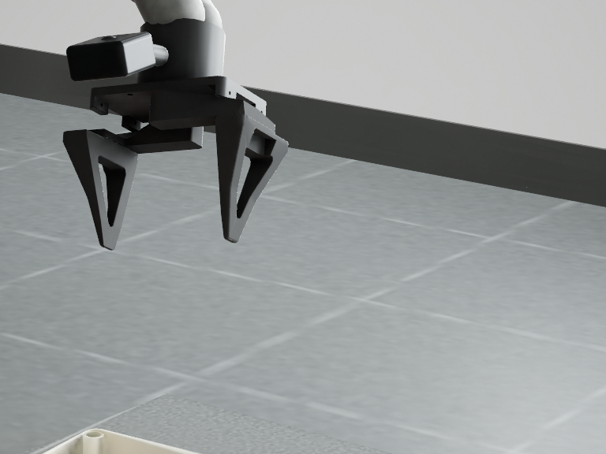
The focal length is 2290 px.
the depth at the surface at 226,195? Round it. Answer: I'd say 1.5 m.
Camera distance of the surface at 128,105? Round it. Answer: I'd estimate 1.5 m.
I wonder if the surface at 58,452 is further away from the camera than the surface at 227,205. Answer: yes
Find the distance between the surface at 235,146 and the camera. Round it. Answer: I'd estimate 1.5 m.
Is the gap between the camera and the surface at 104,217 smaller than 3.1 m? Answer: yes
I want to know how far the surface at 121,186 is from the camera. Round it. Answer: Close to 1.5 m.
Checking: how far is the surface at 104,217 from the surface at 226,195? Round it. Answer: 0.1 m or so.
